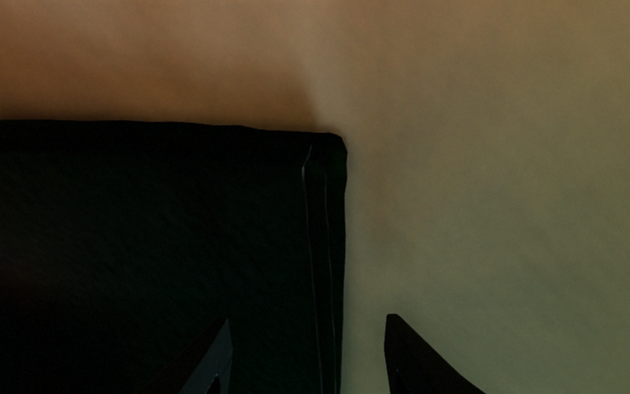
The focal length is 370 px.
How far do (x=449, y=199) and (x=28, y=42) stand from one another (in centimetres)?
12.4

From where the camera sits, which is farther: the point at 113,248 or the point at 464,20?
the point at 113,248

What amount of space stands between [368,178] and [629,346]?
91 mm

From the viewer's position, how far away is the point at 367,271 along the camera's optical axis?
11.4 centimetres

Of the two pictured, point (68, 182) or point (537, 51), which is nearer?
point (537, 51)

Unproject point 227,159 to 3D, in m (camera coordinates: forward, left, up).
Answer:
(0.096, 0.023, 0.010)

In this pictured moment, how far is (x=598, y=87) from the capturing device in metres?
0.081

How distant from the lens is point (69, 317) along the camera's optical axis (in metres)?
0.132

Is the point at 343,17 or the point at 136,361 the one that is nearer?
the point at 343,17

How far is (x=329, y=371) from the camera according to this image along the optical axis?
125mm

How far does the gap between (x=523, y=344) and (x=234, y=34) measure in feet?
0.403

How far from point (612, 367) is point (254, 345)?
11.1 cm

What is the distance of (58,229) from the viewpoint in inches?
4.45

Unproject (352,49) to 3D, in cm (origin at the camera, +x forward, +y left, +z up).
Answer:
(8.7, -0.9, 3.5)

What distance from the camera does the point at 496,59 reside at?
0.082 metres

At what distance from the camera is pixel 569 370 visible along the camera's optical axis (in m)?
0.115

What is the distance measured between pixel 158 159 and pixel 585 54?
10.3cm

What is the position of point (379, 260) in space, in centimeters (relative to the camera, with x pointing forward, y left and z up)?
(11.1, -1.9, -1.9)

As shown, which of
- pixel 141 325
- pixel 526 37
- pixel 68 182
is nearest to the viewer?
pixel 526 37

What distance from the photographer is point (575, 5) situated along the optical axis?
0.247 feet

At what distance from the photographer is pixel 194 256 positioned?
111 millimetres

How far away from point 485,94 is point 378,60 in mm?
26

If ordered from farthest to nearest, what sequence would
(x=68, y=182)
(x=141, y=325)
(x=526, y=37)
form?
(x=141, y=325), (x=68, y=182), (x=526, y=37)
